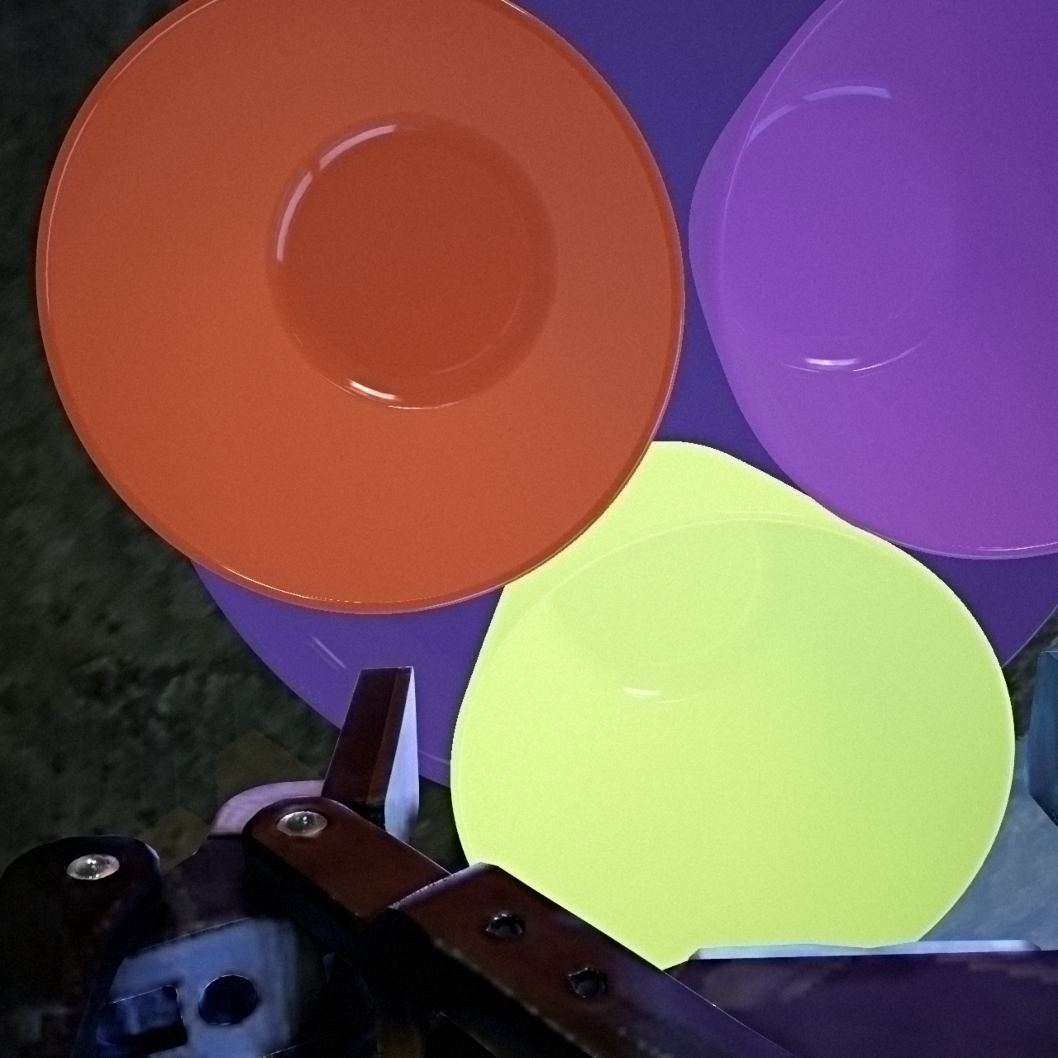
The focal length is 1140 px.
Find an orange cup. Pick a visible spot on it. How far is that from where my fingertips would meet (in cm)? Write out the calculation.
Where the fingertips would meet: at (706, 686), depth ≈ 17.1 cm
Orange cup: at (404, 299), depth ≈ 21.5 cm
Ahead = object depth − fingertip depth = 21.5 − 17.1 = 4.4 cm
Right of the fingertips ≈ -5.0 cm
Down from the fingertips ≈ -6.7 cm
Distance = √(ahead² + right² + down²) = √(4.4² + (-5.0)² + (-6.7)²) = 9.4 cm
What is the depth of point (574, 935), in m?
0.09
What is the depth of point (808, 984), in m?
0.09
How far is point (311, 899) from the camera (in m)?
0.10
